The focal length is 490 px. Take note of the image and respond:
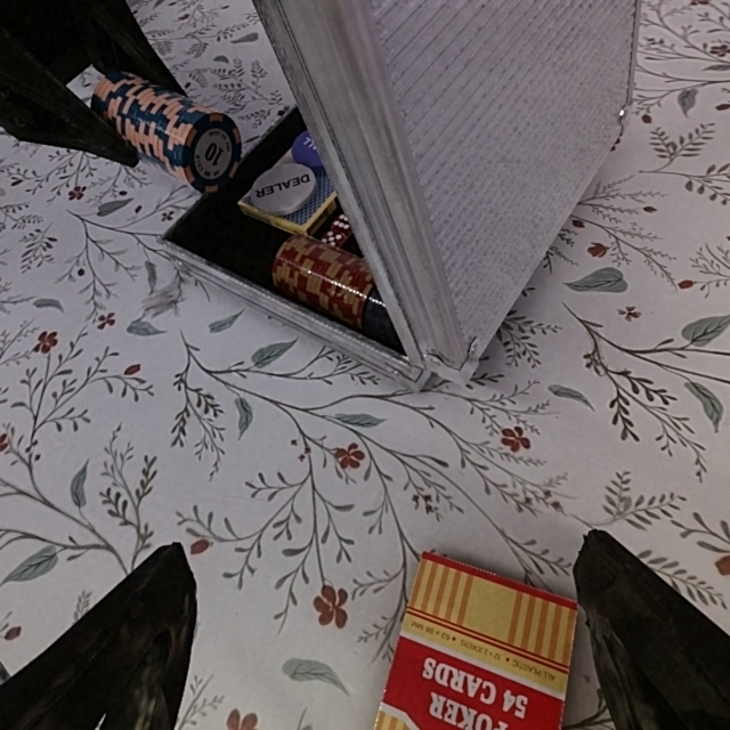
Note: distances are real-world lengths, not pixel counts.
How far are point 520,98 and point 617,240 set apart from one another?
0.159 m

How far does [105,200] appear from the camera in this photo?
16.70 inches

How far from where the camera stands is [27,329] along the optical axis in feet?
1.190

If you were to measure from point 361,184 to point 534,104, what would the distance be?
92mm

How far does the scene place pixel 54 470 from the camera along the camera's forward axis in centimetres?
29.8

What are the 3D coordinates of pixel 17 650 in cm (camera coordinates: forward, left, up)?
(24.9, 17.7, -14.6)

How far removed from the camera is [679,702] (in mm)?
66

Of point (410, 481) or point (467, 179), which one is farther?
point (410, 481)

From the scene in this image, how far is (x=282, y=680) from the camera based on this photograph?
221 mm

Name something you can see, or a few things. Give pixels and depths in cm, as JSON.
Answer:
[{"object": "white dealer button", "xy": [280, 200], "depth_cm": 33.4}]

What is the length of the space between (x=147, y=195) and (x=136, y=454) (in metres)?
0.239

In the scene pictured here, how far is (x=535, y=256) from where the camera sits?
0.248 metres

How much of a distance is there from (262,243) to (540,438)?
226mm

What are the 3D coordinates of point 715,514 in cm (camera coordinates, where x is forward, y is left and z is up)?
(22.2, -15.9, -6.8)

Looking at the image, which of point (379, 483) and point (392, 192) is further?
point (379, 483)

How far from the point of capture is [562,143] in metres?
0.229

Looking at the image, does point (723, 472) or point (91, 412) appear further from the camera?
point (91, 412)

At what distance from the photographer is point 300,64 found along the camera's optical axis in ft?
0.422
